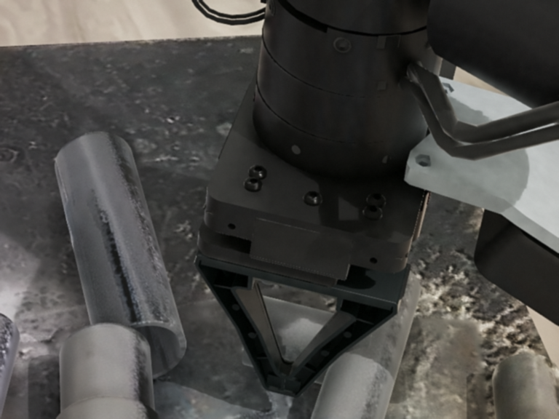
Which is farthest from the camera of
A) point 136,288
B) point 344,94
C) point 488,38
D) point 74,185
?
point 74,185

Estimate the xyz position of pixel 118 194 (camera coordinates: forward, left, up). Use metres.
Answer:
(0.621, 0.062, 0.006)

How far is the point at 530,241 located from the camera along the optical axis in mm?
503

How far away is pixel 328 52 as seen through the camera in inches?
18.78

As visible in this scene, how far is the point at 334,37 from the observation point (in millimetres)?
473

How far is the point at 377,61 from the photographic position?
0.477m

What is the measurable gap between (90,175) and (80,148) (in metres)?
0.018

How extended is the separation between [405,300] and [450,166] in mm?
115

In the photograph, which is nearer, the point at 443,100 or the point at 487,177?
the point at 443,100

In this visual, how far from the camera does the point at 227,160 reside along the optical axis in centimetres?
50.8

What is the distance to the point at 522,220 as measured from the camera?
0.497 meters

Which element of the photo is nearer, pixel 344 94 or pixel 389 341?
pixel 344 94

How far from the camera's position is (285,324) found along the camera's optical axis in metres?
0.588

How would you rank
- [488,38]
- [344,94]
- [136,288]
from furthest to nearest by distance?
1. [136,288]
2. [344,94]
3. [488,38]

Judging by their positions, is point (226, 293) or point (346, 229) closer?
point (346, 229)

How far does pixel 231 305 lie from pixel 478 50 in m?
0.147

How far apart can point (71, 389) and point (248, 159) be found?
0.106 meters

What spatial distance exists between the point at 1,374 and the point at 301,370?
0.105 metres

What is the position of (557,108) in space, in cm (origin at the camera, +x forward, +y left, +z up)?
(41.7, -7.2, 2.6)

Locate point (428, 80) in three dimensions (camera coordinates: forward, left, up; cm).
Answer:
(47.1, -4.3, 3.8)

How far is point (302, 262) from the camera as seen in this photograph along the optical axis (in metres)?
0.502

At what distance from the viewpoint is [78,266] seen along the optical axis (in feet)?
2.006

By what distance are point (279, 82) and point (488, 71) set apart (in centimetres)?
7.9
